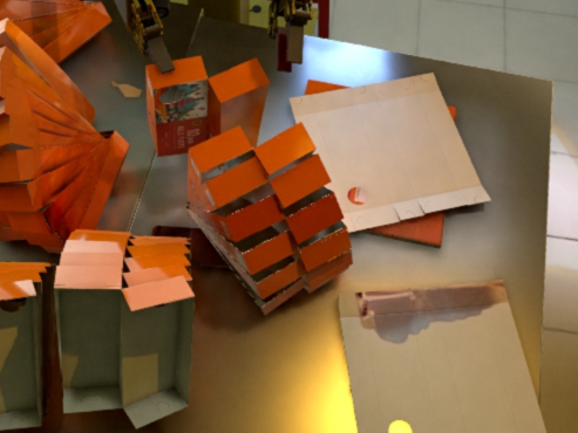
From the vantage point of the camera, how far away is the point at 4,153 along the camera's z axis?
124.9 centimetres

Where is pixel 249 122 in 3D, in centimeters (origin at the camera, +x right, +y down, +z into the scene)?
(-6.9, -16.3, 132.6)

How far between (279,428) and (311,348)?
0.512 feet

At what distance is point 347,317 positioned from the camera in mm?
1407

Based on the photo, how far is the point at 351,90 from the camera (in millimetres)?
1638

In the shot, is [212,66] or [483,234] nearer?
[483,234]

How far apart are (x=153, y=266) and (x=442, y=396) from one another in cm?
57.3

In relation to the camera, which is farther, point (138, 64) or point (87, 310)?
point (138, 64)

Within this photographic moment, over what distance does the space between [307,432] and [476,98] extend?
81.5 centimetres

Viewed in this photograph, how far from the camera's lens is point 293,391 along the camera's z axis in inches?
52.99

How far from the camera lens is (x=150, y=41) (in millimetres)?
1214

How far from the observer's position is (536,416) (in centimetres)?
134.7

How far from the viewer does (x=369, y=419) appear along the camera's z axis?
1326mm

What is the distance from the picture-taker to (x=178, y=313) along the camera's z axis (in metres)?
1.135

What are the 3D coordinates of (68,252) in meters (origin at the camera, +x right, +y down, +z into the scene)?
(-0.328, 0.053, 1.136)

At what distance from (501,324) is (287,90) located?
657 mm

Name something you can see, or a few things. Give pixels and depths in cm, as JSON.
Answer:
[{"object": "box", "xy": [177, 130], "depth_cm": 134.4}]

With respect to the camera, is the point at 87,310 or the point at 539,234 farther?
the point at 539,234
